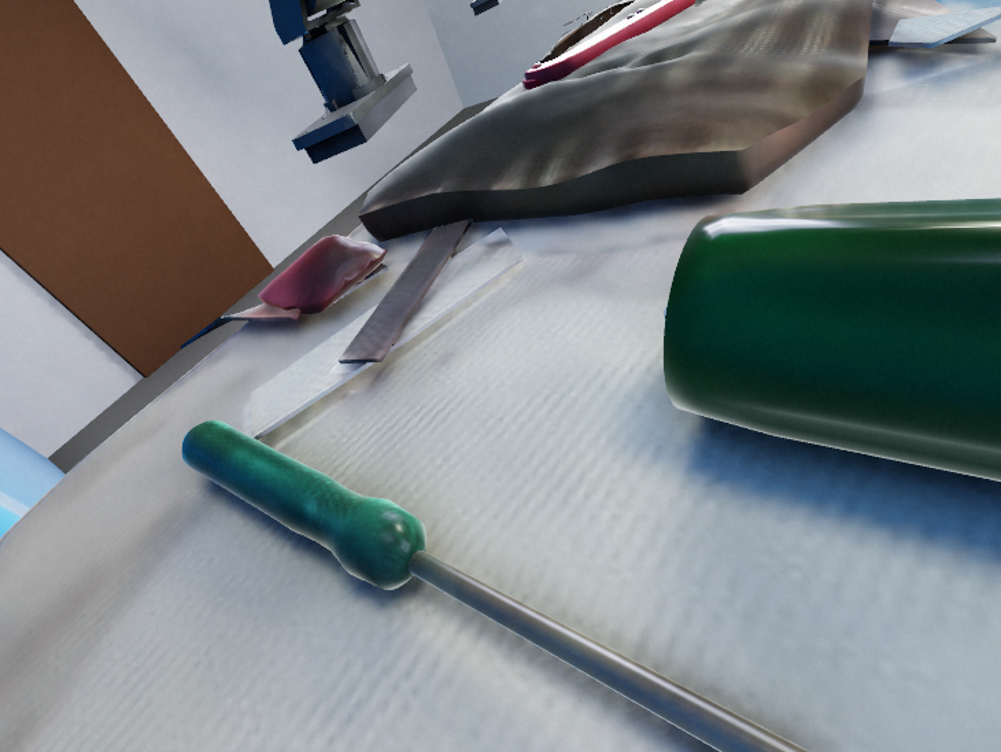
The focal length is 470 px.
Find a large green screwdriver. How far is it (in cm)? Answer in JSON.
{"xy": [827, 339], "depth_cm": 3.7}
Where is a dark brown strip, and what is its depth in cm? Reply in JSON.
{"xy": [429, 254], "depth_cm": 11.8}
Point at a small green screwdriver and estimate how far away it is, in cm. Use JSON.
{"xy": [351, 535], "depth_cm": 5.2}
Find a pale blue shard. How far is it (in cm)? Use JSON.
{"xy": [942, 26], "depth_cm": 9.8}
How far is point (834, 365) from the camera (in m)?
0.037
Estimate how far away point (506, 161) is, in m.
0.118
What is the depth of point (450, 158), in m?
0.133
